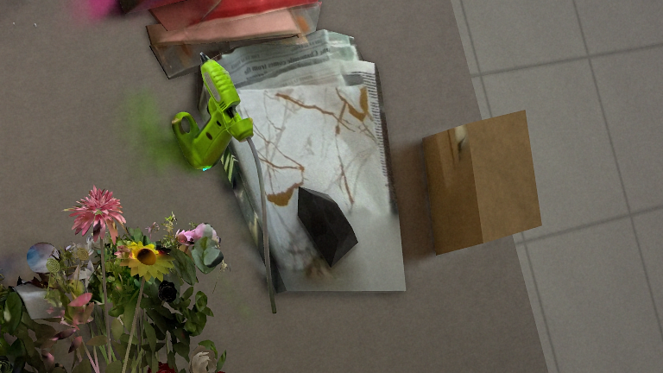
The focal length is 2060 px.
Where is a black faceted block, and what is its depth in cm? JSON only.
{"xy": [320, 223], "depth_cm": 335.4}
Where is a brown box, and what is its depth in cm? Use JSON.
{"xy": [459, 186], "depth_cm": 355.0}
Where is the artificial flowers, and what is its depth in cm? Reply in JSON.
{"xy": [132, 263], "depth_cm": 293.6}
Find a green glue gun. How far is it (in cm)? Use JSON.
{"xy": [206, 143], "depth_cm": 323.1}
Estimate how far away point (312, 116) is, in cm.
344.8
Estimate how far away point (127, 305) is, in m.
3.012
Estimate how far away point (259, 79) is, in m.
3.388
